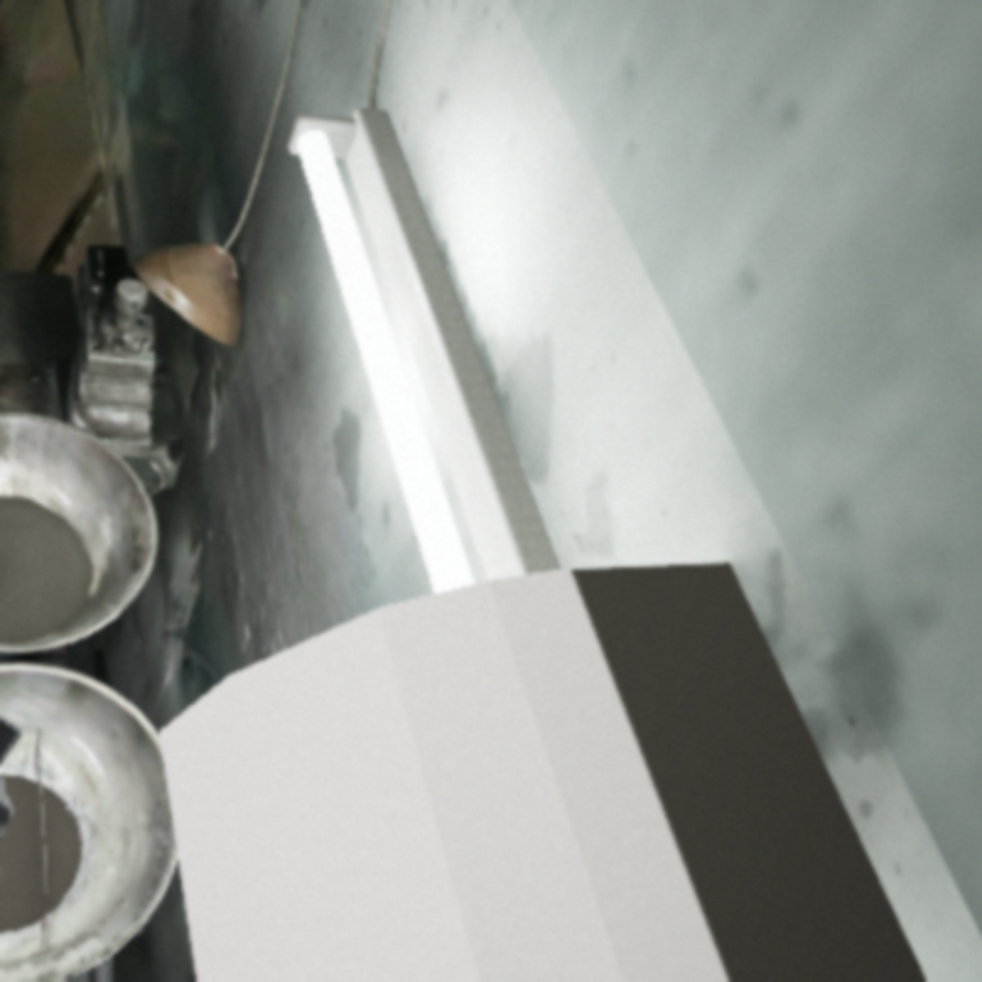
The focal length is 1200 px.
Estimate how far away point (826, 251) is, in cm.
54.7
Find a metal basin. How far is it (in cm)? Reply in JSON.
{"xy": [30, 514], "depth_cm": 139.0}
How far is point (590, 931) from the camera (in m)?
0.482
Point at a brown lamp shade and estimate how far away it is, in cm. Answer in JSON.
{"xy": [180, 281], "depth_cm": 133.7}
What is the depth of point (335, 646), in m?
0.574
